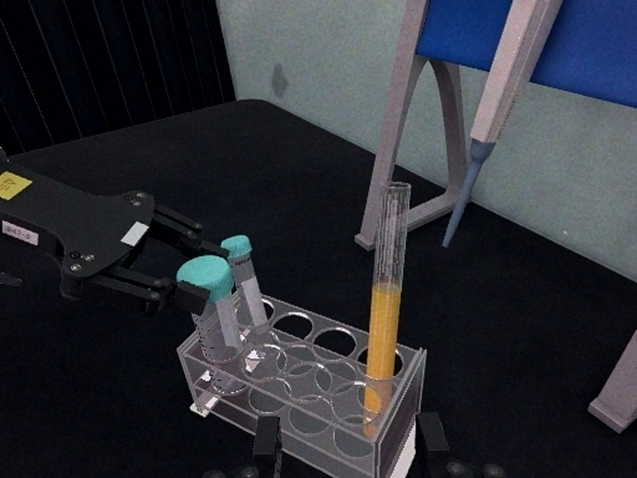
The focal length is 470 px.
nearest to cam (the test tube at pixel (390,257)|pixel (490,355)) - the test tube at pixel (390,257)
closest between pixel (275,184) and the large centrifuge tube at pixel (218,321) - the large centrifuge tube at pixel (218,321)
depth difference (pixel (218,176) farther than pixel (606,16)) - 0.396 meters
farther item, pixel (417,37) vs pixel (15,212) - pixel (417,37)
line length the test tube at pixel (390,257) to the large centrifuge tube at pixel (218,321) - 0.117 meters
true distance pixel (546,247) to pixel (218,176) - 0.453 meters
